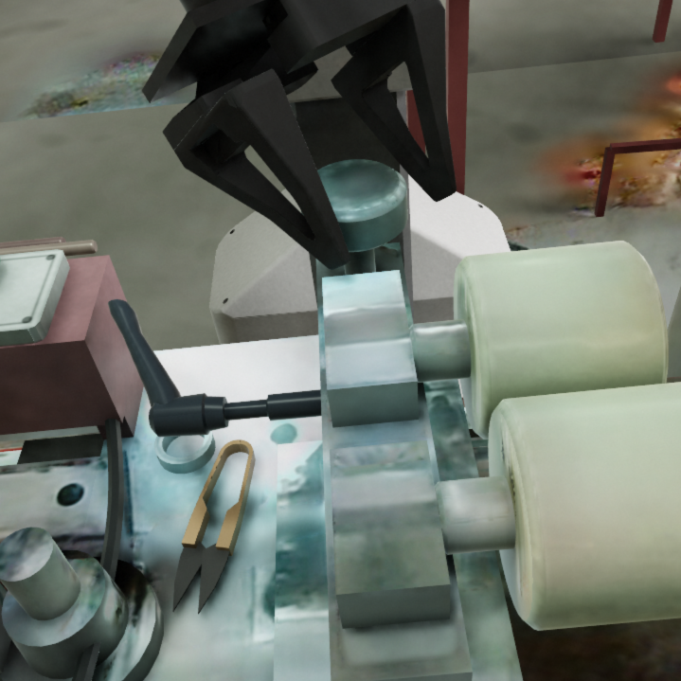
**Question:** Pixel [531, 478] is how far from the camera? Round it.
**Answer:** 20 centimeters

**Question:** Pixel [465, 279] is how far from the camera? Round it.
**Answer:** 26 centimeters

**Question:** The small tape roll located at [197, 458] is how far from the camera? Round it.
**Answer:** 42 centimeters

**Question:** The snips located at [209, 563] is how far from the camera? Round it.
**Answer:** 37 centimeters

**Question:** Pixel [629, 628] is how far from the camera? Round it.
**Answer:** 43 centimeters

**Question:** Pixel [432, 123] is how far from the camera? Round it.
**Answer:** 31 centimeters

